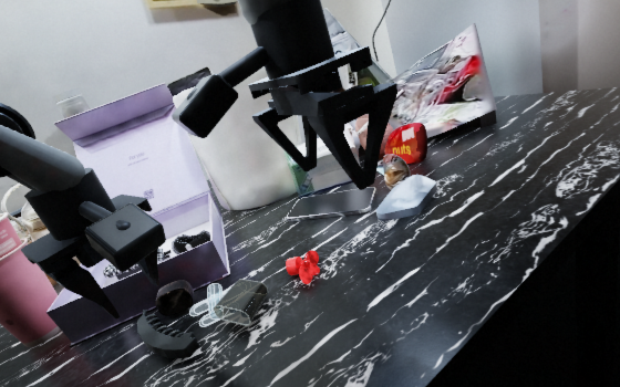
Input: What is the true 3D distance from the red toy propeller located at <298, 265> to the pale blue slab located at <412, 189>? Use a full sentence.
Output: The real-world distance between the red toy propeller located at <298, 265> and the pale blue slab located at <412, 189> is approximately 204 millimetres.
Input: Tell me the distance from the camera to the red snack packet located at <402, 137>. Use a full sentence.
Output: Along the camera's viewing axis, the red snack packet located at <402, 137> is 611 millimetres out.
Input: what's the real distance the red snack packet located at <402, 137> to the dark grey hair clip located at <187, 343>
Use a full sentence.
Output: Measured in 3D, the distance from the red snack packet located at <402, 137> to the dark grey hair clip located at <187, 343> is 478 millimetres.
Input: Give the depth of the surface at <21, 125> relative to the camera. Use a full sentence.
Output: Along the camera's viewing axis, the surface at <21, 125> is 244 millimetres out.
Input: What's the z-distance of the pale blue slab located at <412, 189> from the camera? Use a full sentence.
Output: From where the picture was taken, the pale blue slab located at <412, 189> is about 483 millimetres away.
